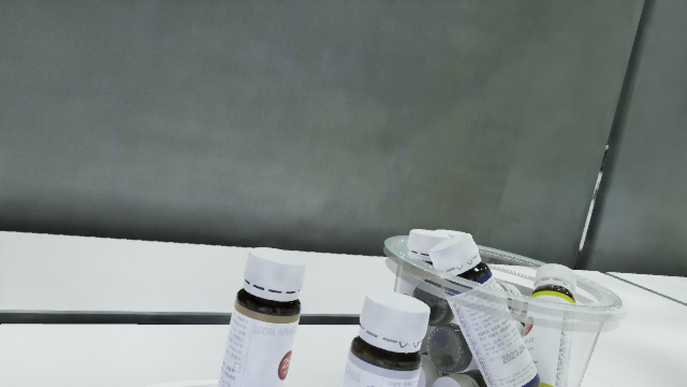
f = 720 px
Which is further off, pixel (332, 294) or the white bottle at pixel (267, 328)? Probably pixel (332, 294).
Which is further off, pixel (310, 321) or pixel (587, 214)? Probably pixel (587, 214).
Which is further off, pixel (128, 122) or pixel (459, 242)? Probably pixel (128, 122).
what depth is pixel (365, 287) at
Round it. Roughly 0.56 m from the viewpoint.
